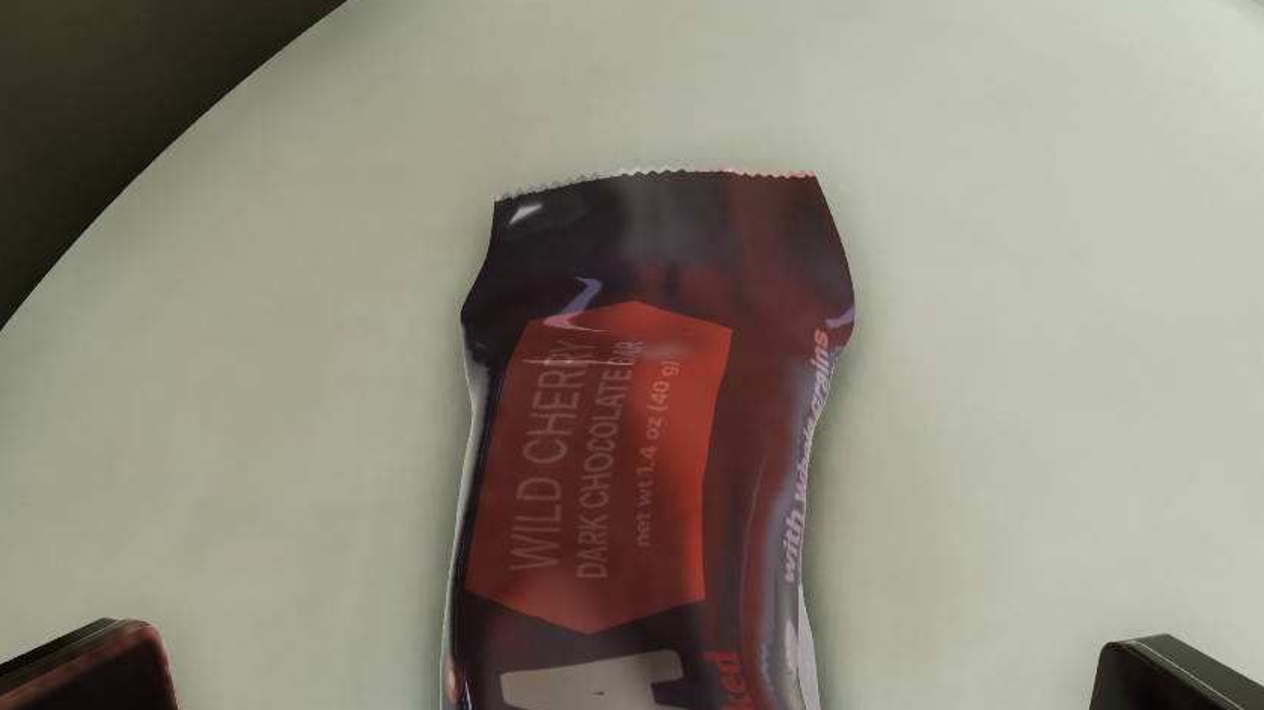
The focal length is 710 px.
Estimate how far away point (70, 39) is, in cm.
9.9
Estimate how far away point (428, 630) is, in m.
0.085
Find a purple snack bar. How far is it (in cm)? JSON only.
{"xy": [609, 644], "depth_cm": 6.9}
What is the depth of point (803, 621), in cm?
7.9
